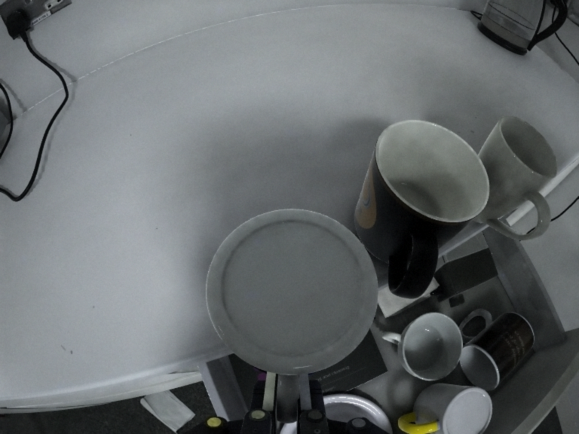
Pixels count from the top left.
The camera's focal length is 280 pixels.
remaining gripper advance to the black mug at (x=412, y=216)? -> 22 mm
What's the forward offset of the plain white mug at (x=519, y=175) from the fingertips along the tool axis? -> 30 mm
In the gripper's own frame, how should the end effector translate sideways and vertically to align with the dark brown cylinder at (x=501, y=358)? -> right 293 mm and down 103 mm
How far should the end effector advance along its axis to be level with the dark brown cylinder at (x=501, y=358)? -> 123 mm
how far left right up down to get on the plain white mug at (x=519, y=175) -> right 183 mm and up 129 mm
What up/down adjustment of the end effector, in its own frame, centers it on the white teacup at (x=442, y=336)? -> down 96 mm
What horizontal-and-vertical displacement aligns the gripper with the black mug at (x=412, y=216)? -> right 77 mm and up 97 mm
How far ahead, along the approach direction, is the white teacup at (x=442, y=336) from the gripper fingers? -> 208 mm
